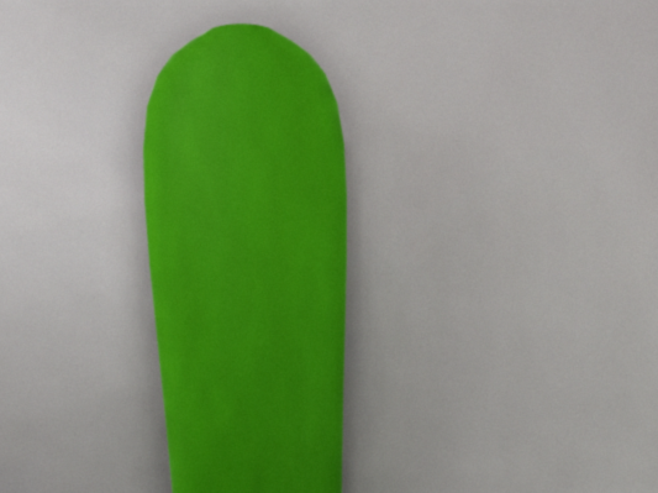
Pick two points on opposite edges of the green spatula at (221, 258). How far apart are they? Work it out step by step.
Real span: about 2.6 cm
Edges: (149, 258), (346, 258)
Span in the image = 346 - 149 = 197 px
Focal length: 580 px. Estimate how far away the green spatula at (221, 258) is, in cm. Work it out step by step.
Depth = focal length * real span / span in the image = 580 * 2.6 / 197 = 7.7 cm
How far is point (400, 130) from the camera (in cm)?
9.7
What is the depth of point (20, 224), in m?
0.093
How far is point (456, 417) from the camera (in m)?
0.095
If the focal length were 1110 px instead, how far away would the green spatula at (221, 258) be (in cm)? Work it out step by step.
Depth = focal length * real span / span in the image = 1110 * 2.6 / 197 = 14.6 cm
